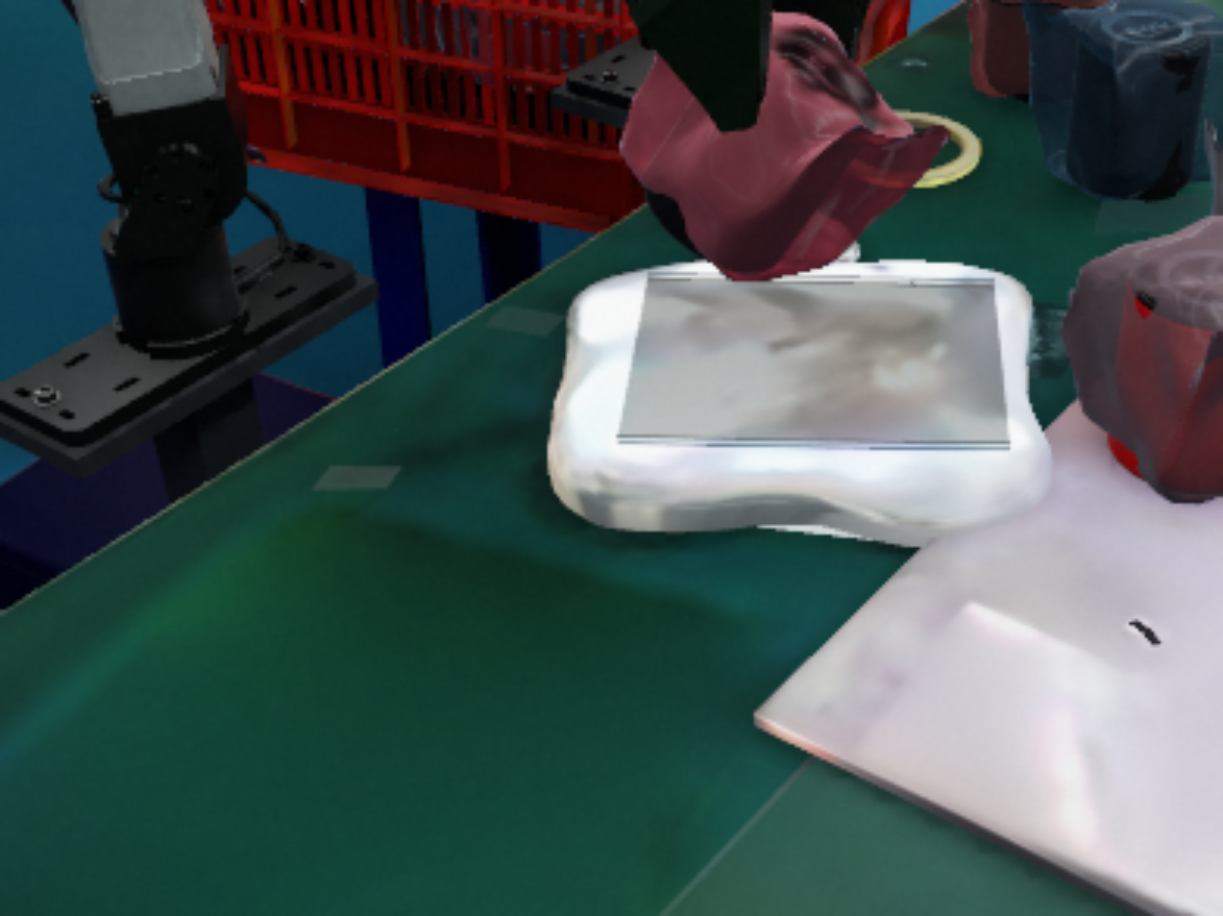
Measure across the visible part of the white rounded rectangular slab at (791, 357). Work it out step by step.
Physical size ~ 19.3 cm
Edge pixels: (632, 354), (1003, 362)
Size in pixels = sqrt((1003 - 632)**2 + (362 - 354)**2) = 371 px
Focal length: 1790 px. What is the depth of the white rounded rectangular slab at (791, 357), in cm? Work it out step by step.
Distance = focal length * physical size / size in pixels = 1790 * 19.3 / 371 = 93.1 cm
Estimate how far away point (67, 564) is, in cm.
131.9
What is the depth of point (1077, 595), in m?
0.805
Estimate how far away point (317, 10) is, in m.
1.604
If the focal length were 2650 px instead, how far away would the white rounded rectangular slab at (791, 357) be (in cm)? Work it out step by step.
Distance = focal length * physical size / size in pixels = 2650 * 19.3 / 371 = 137.9 cm
